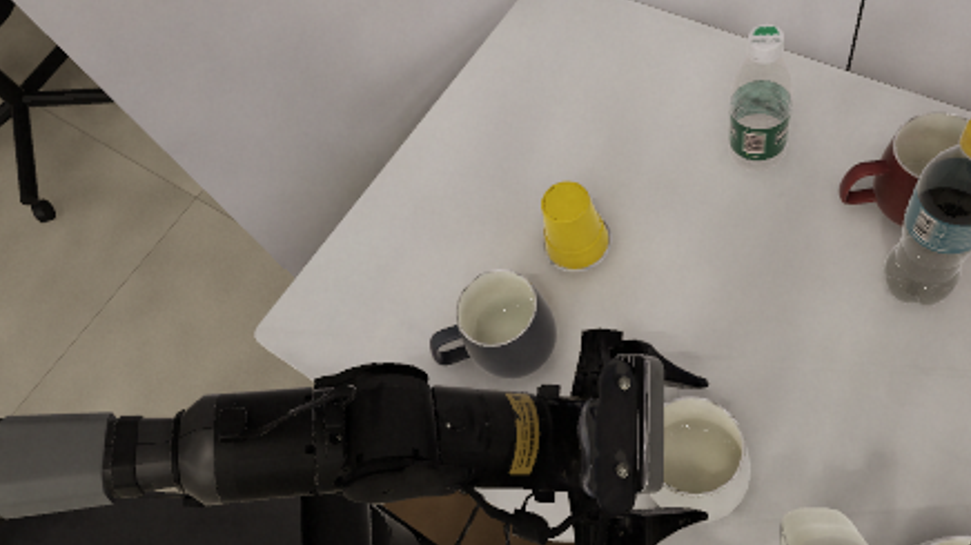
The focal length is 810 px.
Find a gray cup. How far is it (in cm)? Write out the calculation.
Pixel: (524, 321)
Opposite edges: (456, 303), (545, 364)
Apparent size = sqrt((545 - 456)^2 + (364 - 303)^2) = 108 px
Actual size ≈ 10.5 cm
Distance from the camera = focal length * actual size / apparent size = 810 * 10.5 / 108 = 78.8 cm
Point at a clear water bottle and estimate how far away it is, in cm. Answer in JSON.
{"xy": [762, 74], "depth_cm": 73.8}
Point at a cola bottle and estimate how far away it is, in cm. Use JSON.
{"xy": [934, 239], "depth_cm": 64.4}
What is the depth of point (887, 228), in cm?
80.0
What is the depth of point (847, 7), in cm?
82.3
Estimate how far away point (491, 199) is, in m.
0.920
